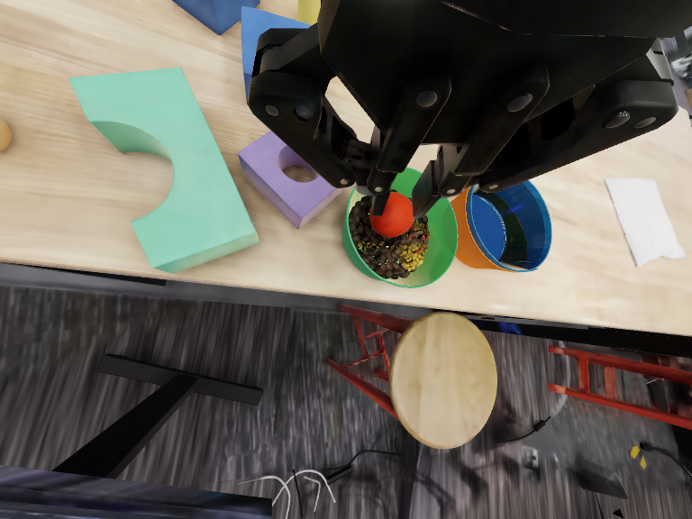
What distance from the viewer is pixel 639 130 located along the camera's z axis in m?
0.075

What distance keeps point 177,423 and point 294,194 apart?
1.231 metres

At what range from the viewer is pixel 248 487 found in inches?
38.64

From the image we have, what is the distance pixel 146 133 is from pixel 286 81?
17.9cm

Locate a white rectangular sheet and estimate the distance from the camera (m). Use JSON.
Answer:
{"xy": [625, 193], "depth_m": 0.440}

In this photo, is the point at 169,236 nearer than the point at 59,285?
Yes

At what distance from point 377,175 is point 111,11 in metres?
0.328

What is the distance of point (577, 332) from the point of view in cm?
78.3

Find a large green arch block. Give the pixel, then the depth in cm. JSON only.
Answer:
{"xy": [165, 96], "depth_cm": 18.2}

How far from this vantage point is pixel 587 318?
0.347 meters

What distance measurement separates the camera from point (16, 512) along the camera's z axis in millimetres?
207

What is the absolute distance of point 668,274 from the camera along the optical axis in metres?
0.441

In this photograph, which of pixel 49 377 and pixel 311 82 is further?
pixel 49 377

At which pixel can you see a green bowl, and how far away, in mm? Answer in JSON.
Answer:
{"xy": [447, 231], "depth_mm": 242}

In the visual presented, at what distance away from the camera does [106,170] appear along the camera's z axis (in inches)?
7.64

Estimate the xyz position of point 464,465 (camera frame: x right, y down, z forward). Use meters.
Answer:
(0.678, 1.178, 1.308)

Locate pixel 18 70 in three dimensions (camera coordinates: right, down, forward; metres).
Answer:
(-0.269, -0.155, 0.188)

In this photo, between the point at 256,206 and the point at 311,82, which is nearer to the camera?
the point at 311,82

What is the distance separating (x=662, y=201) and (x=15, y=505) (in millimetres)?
1075

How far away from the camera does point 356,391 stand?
119.1 centimetres

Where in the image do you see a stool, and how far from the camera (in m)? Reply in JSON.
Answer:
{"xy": [461, 376], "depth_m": 0.617}
